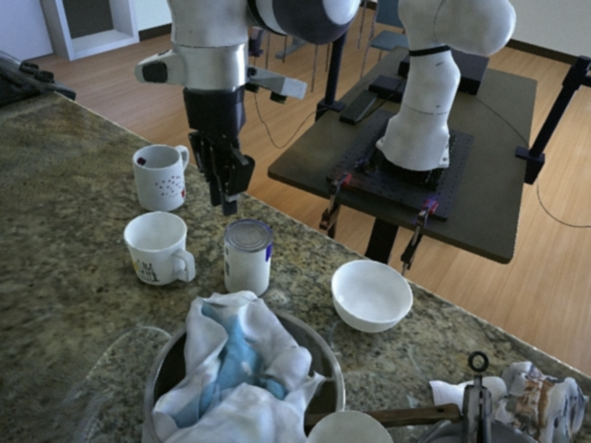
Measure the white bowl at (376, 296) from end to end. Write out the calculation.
Physical size ≈ 12.6 cm
Opposite edges: (340, 266), (397, 322)
Size in the image = sqrt((397 - 340)^2 + (322 - 266)^2) = 80 px
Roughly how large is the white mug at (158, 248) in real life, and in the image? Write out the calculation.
Physical size ≈ 12.0 cm
Opposite edges: (150, 212), (167, 283)
Size in the image = sqrt((167 - 150)^2 + (283 - 212)^2) = 73 px
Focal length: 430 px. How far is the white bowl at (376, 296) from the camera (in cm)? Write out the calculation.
Depth = focal length * physical size / size in the image = 430 * 12.6 / 80 = 67.7 cm
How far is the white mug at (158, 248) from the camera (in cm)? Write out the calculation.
Depth = focal length * physical size / size in the image = 430 * 12.0 / 73 = 70.7 cm
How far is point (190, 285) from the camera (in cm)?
72.3
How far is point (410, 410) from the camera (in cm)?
47.5
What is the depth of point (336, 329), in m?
0.683
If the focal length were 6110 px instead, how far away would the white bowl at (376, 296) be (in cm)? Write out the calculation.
Depth = focal length * physical size / size in the image = 6110 * 12.6 / 80 = 962.3 cm
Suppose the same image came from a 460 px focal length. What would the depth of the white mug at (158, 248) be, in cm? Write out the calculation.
Depth = focal length * physical size / size in the image = 460 * 12.0 / 73 = 75.6 cm
